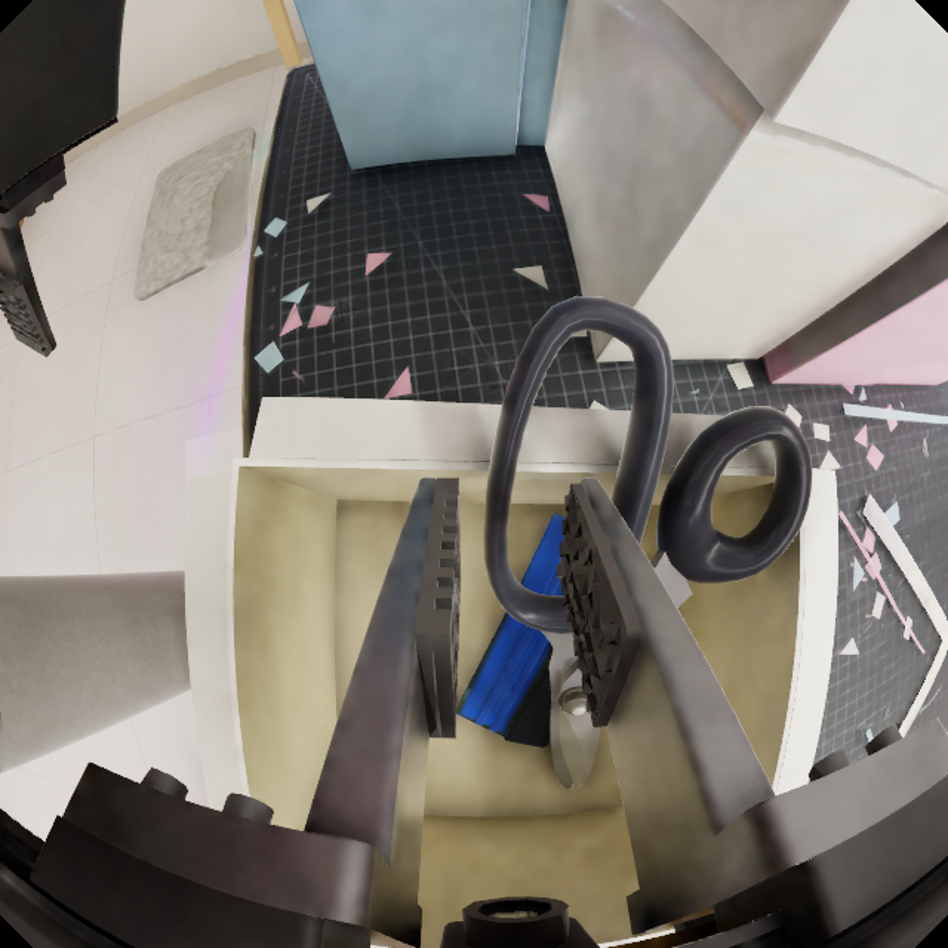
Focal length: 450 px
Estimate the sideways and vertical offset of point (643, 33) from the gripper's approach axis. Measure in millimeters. The gripper should go 47 mm to the right and 137 mm up.
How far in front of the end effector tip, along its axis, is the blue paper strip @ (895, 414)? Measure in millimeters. I'd say 132 mm.
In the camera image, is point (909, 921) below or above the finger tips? In the camera image, point (909, 921) is below the finger tips.
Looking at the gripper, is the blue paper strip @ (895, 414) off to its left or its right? I'd say right.
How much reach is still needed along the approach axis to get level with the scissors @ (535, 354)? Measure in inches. I'd say 0.5 in.
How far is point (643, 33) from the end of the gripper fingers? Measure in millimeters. The gap is 159 mm.
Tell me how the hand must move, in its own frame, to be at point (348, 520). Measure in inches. In the gripper's own frame, the offset from the fingertips to point (348, 520) is 2.5 in to the left, 2.2 in down and 3.6 in forward.
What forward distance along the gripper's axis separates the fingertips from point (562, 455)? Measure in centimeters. Approx. 2.5 cm.
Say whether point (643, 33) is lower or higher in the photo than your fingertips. Point (643, 33) is higher in the photo.
